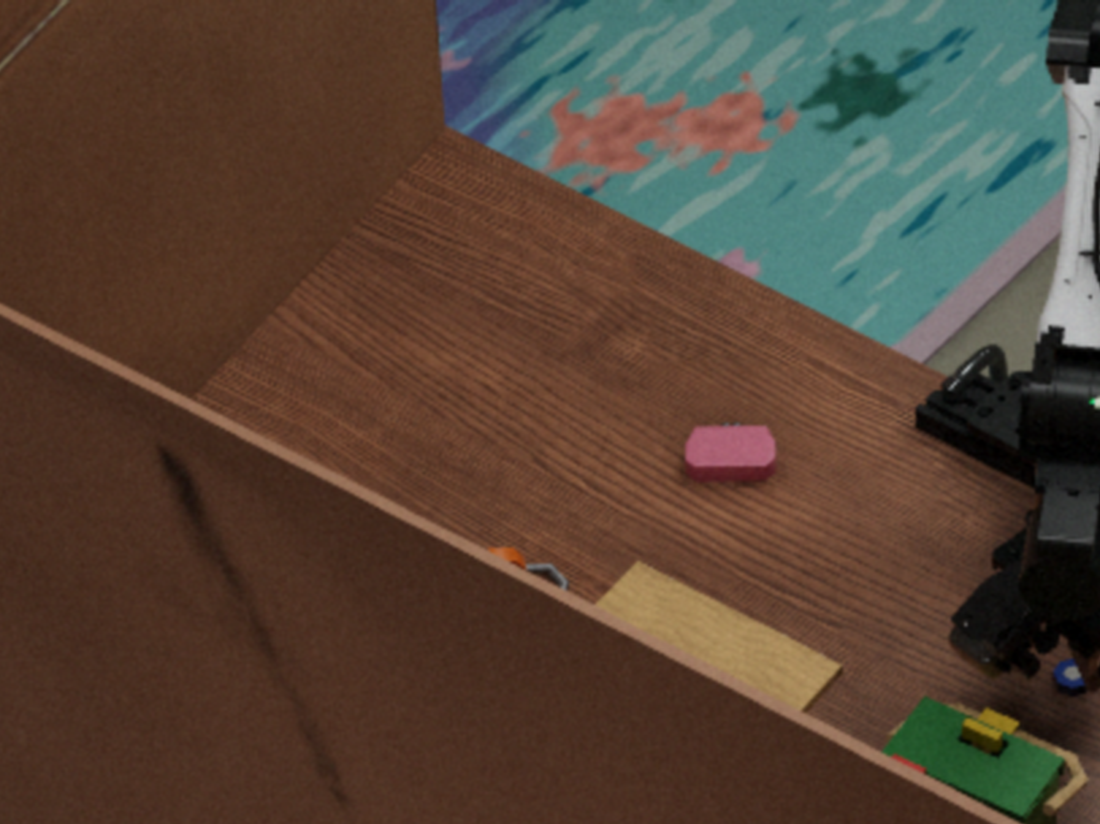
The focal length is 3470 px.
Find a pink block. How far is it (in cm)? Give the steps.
Position in the image: (713, 456)
Edge pixels: (686, 452), (774, 452)
Apparent size = 774 − 686 = 88 px
Physical size ≈ 6.6 cm
Distance = focal length × physical size ÷ apparent size = 3470 × 6.6 ÷ 88 = 260.2 cm
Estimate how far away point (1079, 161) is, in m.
2.227
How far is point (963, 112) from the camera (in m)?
4.021
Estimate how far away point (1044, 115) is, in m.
4.013
